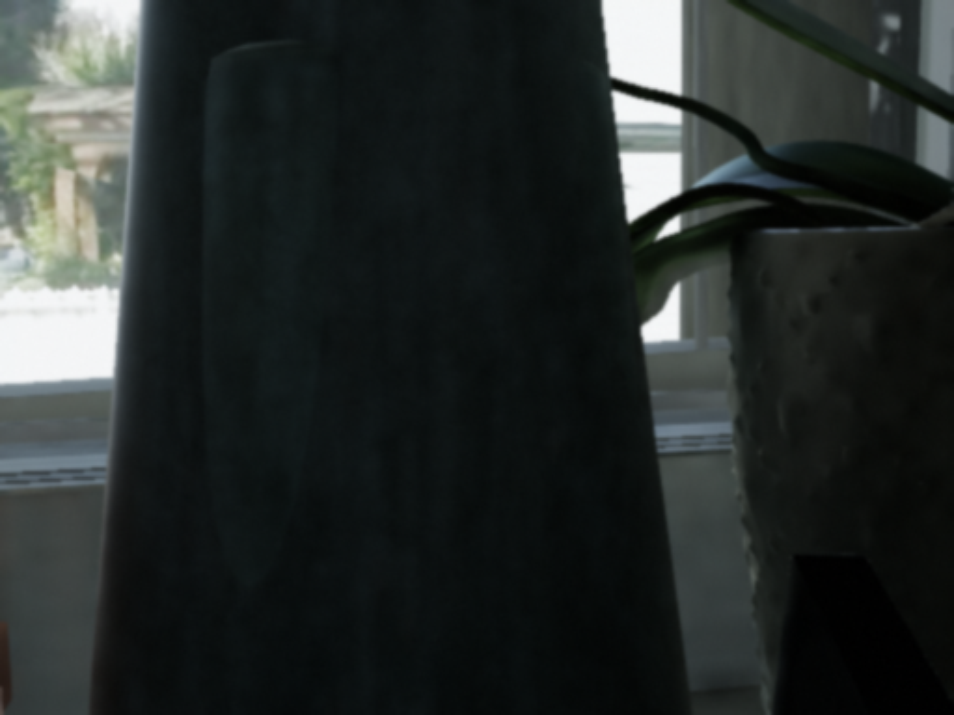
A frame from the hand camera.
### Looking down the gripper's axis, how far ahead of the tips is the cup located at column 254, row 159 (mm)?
17 mm.

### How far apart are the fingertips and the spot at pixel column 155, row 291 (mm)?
41 mm.

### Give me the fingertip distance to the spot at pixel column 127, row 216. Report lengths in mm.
53 mm.

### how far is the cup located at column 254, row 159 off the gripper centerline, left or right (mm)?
Left 12 mm.

